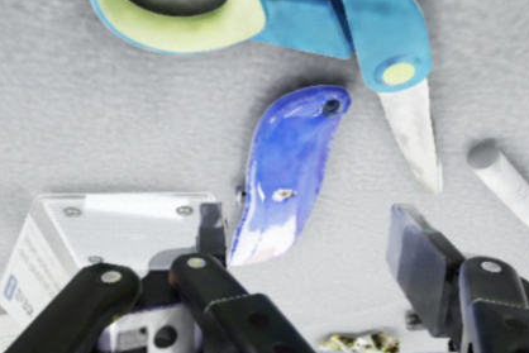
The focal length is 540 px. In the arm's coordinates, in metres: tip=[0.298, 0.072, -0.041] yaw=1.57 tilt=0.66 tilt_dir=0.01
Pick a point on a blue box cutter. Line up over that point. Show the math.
Blue box cutter: at (279, 198)
Going straight down, the gripper lands at: (296, 140)
Gap right in the picture ~ -0.001 m
Gap up in the picture ~ -0.041 m
Picture right, in the arm's axes = (cos(yaw), sin(yaw)) = (cos(1.57), sin(1.57)) = (0.001, 1.000)
Picture up, in the arm's axes = (-sin(yaw), cos(yaw)) = (-1.000, 0.001)
Move = gap right * picture right + gap up * picture up = -0.001 * (0.001, 1.000) + (-0.041) * (-1.000, 0.001) = (0.041, -0.001) m
Target = tip + move = (0.298, 0.072) + (0.041, -0.001) = (0.339, 0.071) m
Distance to move = sqrt(0.041**2 + (-0.001)**2) = 0.041 m
Lined up before the move (within 0.02 m)? 0.041 >= 0.02, so no
